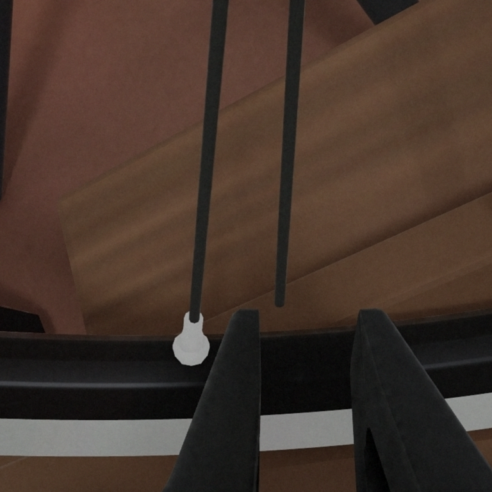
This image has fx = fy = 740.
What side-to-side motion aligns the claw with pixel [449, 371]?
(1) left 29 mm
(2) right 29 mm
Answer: 2
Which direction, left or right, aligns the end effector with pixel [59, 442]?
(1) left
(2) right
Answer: 1
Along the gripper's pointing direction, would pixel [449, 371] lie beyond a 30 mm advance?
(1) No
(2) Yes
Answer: 1
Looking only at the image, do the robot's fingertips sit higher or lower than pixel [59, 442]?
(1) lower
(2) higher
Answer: 2
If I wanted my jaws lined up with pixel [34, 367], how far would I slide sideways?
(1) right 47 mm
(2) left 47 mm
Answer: 2
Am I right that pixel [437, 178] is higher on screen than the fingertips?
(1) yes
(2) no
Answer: 1
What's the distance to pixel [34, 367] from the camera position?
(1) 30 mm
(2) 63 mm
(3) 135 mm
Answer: 3
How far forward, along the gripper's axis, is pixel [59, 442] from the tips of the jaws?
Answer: 9 mm.
